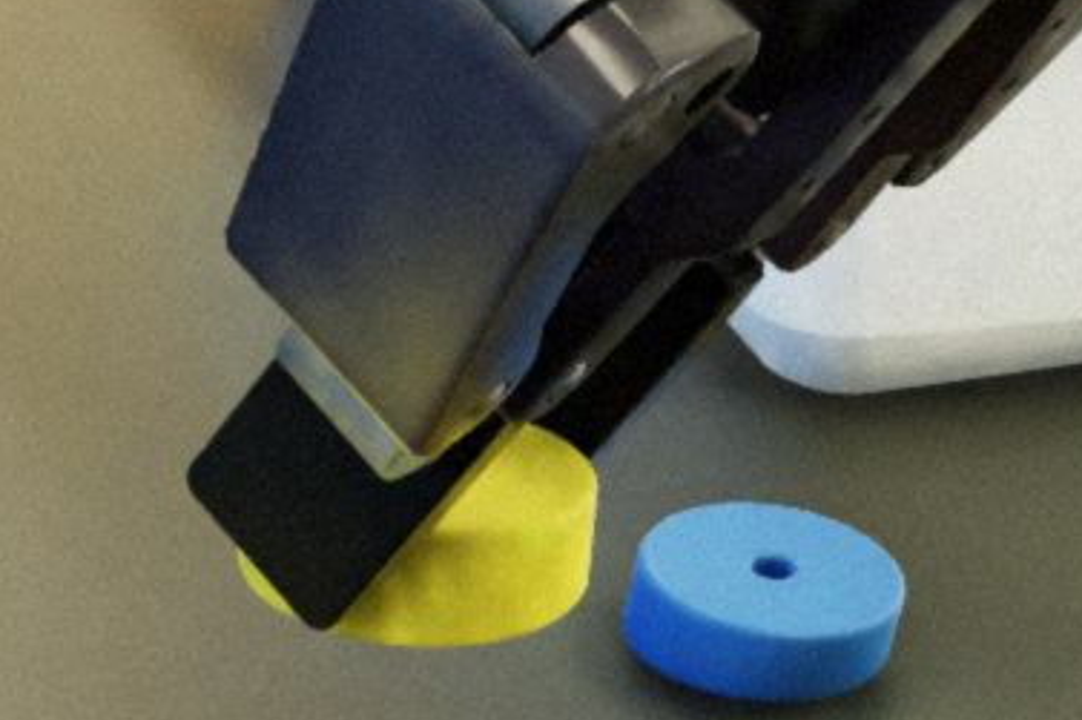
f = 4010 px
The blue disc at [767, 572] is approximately 4 cm in width.
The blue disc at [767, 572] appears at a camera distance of 54 cm.
